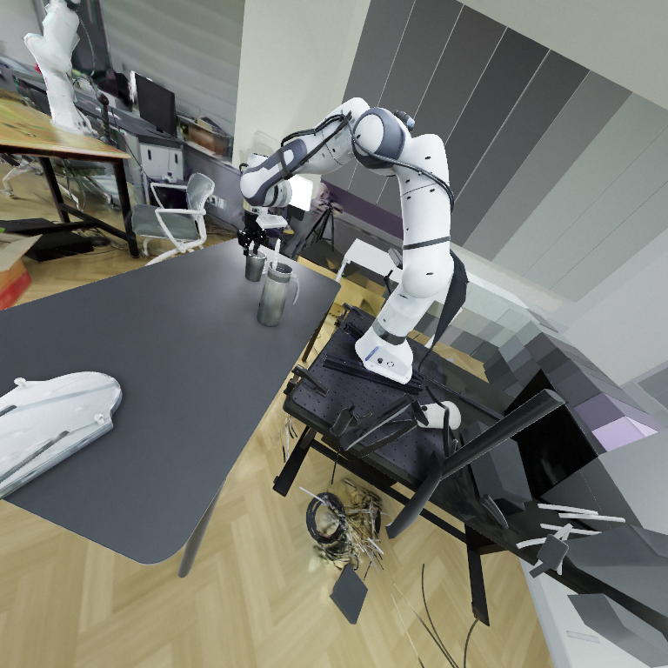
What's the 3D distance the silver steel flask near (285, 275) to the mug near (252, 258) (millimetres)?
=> 330 mm
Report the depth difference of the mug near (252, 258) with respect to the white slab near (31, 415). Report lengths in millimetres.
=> 554 mm
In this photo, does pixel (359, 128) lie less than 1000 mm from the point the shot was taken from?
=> Yes
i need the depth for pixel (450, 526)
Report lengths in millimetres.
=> 1225 mm
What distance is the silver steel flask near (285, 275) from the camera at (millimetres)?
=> 731 mm
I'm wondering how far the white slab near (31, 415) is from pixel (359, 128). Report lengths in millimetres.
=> 850 mm
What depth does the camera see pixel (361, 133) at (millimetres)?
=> 475 mm
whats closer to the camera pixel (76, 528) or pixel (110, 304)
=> Pixel (76, 528)
